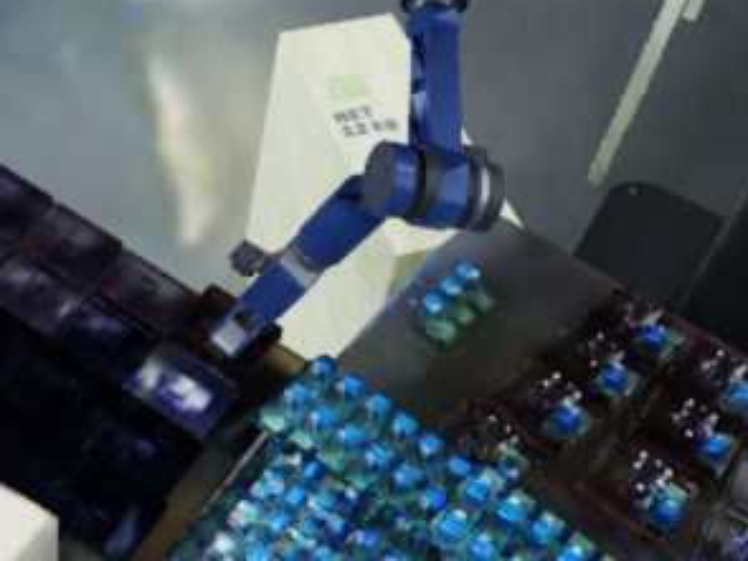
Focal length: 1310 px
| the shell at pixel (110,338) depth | 1.32 metres |
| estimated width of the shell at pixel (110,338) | 0.09 metres |
